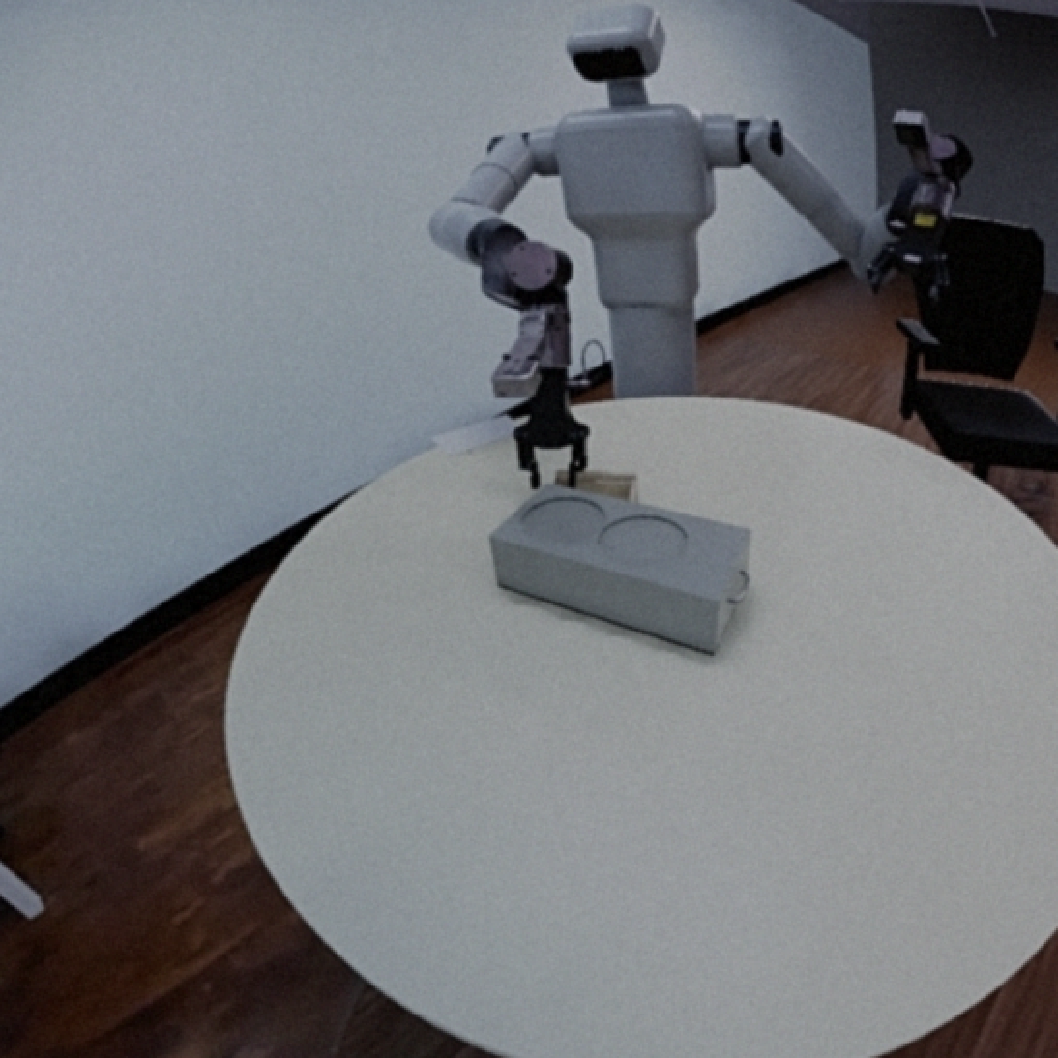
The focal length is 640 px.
<question>Please estimate the real-world length of the grey box, taking its longest visible dimension. Measure in meters. Use a full sentence.</question>
<answer>Tip to tip, the grey box measures about 0.263 meters.</answer>
<question>Camera-wise, the grey box or the white card at (480, 434), which is closer? Use a full sentence.</question>
<answer>In the comparison between the grey box and the white card at (480, 434), the closer to the camera is the grey box.</answer>
